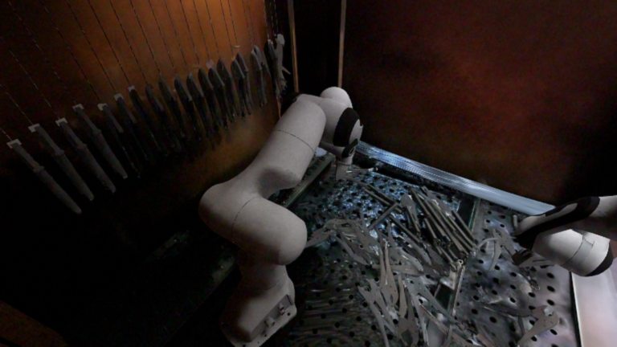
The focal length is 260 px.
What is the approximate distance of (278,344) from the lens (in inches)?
30.53

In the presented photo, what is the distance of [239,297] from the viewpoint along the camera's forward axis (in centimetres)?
67.1

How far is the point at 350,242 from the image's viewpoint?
1.040 m

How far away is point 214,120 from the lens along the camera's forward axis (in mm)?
962

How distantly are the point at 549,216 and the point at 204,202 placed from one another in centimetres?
80.5

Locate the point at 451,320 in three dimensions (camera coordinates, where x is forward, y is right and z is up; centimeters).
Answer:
(74.7, 40.6, -41.8)

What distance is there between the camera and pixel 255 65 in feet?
3.352

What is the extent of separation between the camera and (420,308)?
2.586ft

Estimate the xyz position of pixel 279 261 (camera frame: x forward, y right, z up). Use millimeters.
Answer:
(481, -54, -161)

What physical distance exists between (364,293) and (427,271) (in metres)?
0.228

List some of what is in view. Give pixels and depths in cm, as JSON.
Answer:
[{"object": "heaped pliers", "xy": [423, 267], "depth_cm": 90.4}]

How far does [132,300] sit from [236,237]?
594mm

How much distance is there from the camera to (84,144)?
24.12 inches

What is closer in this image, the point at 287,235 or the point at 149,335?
the point at 287,235

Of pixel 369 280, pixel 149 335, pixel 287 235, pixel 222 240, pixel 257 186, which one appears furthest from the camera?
pixel 222 240

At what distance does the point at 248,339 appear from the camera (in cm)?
65.7

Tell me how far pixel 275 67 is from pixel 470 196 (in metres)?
1.020

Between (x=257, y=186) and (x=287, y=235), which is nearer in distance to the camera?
(x=287, y=235)
